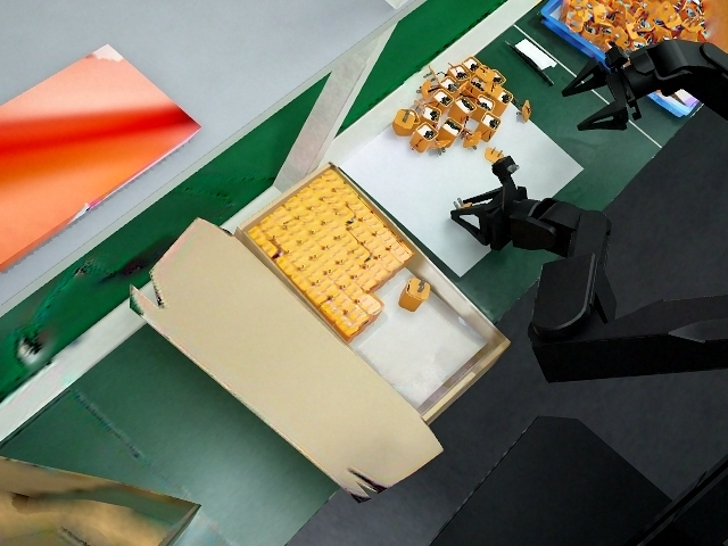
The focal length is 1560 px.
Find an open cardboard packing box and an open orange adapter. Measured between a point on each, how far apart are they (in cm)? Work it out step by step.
Open cardboard packing box: at (323, 400), depth ≈ 211.1 cm
Open orange adapter: at (481, 104), depth ≈ 264.8 cm
Offset across the image ≈ 52.6 cm
Depth offset = 264.8 - 211.1 = 53.7 cm
Distance = sqrt(offset across the image^2 + depth offset^2) = sqrt(52.6^2 + 53.7^2) = 75.2 cm
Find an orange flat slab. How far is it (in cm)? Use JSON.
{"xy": [49, 145], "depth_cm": 169.1}
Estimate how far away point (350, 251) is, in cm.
230.1
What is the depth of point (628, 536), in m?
2.909
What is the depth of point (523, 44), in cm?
282.7
